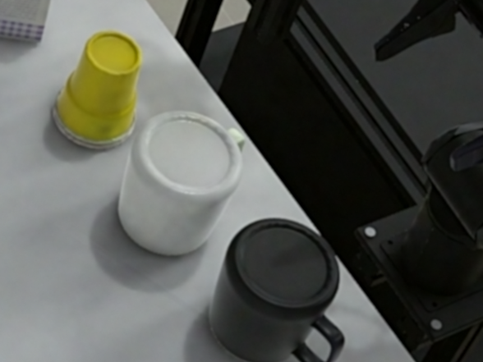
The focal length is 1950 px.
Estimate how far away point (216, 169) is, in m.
1.59
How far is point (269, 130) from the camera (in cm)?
232.0
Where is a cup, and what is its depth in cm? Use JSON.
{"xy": [269, 277], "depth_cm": 153.7}
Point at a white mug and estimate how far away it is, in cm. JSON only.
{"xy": [200, 157], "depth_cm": 159.8}
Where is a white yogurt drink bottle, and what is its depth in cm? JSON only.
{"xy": [17, 25], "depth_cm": 173.8}
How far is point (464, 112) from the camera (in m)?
1.90
